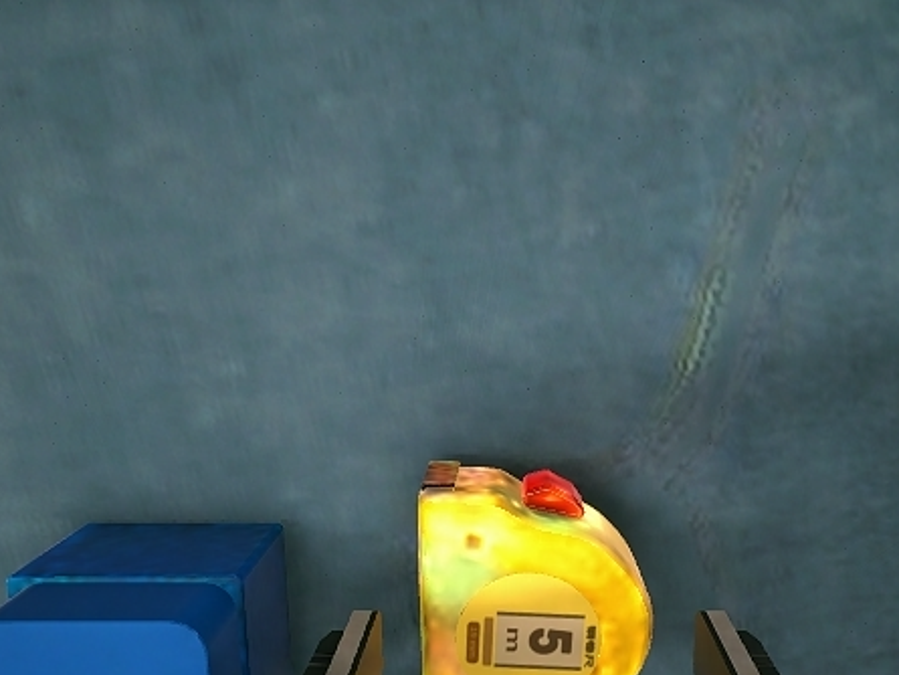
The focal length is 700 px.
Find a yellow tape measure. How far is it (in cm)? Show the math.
Pixel: (532, 655)
Edge pixels: (420, 594), (652, 620)
Size in the image = √((652 - 420)² + (620 - 594)²) = 233 px
True size ≈ 6.4 cm
Distance from the camera = focal length · true size / size in the image = 700 · 6.4 / 233 = 19.2 cm
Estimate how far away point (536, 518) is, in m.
0.191
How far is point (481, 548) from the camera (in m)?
0.188
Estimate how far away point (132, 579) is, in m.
0.186
